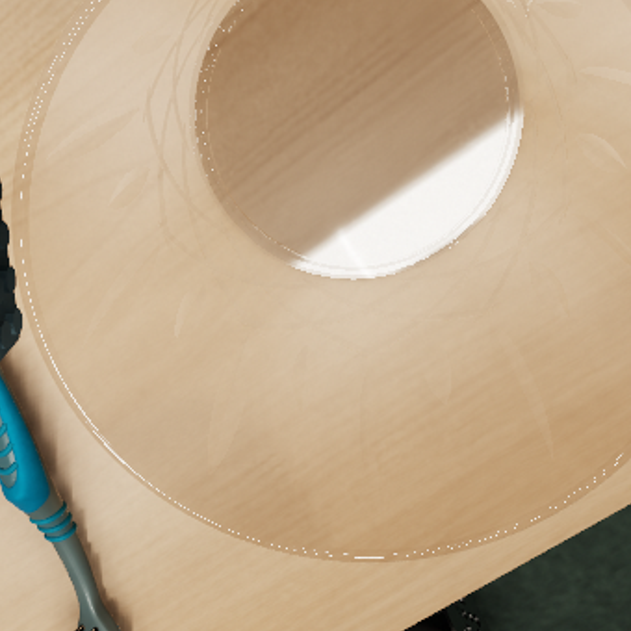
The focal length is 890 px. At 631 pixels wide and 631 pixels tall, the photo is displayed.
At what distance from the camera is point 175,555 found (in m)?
0.23

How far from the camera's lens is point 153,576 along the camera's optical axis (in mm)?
232

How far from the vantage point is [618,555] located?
98.0cm

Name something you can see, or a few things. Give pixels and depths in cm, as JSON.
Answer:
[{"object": "transparent mug", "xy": [463, 140], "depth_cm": 18.6}]

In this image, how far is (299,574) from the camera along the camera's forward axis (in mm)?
230

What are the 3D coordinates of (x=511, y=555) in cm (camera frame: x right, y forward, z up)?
(5.0, 22.6, -6.2)

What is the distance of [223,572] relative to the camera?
23.1cm

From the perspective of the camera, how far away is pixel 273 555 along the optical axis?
0.23 metres

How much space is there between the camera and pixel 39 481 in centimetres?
20.9

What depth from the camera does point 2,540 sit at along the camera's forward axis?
22.9cm
